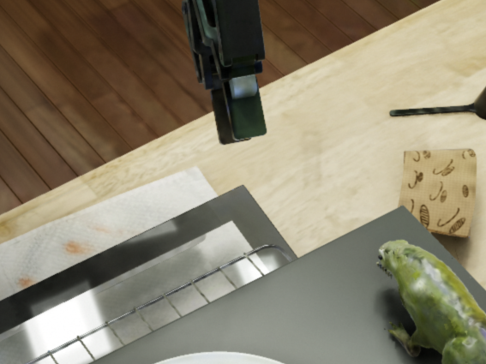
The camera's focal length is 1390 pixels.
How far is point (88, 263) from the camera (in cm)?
108.9
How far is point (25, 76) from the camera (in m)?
2.66
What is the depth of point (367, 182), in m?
1.23
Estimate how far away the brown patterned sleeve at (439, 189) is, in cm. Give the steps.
Actual size ≈ 6.3 cm
Edges: (401, 185), (475, 193)
Size in the image = √((475 − 401)² + (193 − 185)²) = 74 px
Depth = focal length × actual size / size in the image = 1390 × 6.3 / 74 = 118.3 cm
